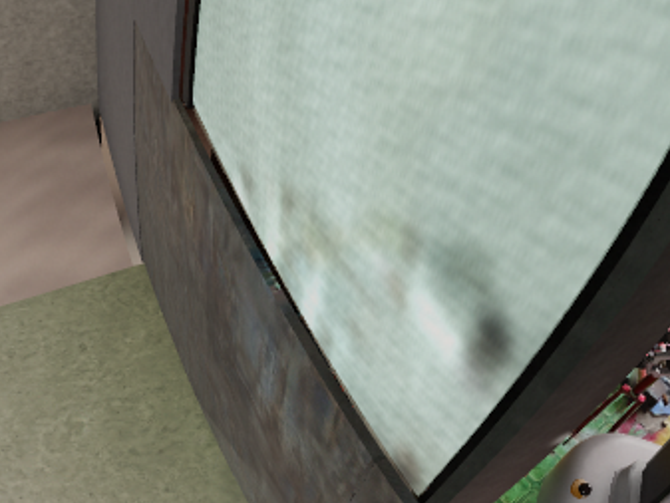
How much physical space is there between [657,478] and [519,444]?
1.075 metres

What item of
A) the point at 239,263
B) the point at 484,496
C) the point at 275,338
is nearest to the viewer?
the point at 484,496

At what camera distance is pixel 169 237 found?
4.437 feet

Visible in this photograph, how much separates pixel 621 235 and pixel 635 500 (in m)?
1.289

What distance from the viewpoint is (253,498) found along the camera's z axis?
4.337ft

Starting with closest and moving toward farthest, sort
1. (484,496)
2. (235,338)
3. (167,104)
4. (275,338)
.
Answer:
(484,496)
(275,338)
(235,338)
(167,104)

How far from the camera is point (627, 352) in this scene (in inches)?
13.03

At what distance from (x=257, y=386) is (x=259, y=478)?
374mm

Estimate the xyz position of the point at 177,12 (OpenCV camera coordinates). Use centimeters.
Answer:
(-29.8, -42.6, 90.7)

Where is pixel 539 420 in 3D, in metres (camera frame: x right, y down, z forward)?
(0.150, 0.133, 0.381)

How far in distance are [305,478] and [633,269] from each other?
714 mm

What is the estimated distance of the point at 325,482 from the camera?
0.761m

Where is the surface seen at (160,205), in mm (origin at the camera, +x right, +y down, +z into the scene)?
(-463, -109, 1393)

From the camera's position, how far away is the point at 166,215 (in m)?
1.340

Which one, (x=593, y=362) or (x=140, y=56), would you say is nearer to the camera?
(x=593, y=362)

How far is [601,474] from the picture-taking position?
133.5 centimetres

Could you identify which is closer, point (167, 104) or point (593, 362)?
point (593, 362)

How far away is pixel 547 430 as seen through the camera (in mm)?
404

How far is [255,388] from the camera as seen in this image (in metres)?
0.953

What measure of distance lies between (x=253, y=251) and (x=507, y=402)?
1.522 feet

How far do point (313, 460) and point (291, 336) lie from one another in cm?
21.2

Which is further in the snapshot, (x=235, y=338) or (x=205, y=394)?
(x=205, y=394)

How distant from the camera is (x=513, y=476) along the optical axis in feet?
1.588
